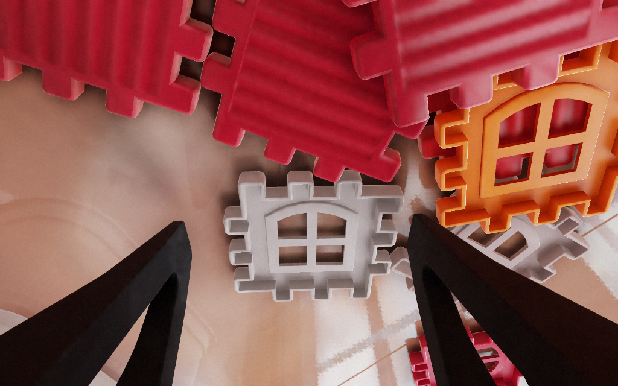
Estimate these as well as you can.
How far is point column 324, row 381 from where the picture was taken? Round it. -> 19 centimeters
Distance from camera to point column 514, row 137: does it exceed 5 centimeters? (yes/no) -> yes
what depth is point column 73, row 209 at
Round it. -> 12 centimeters
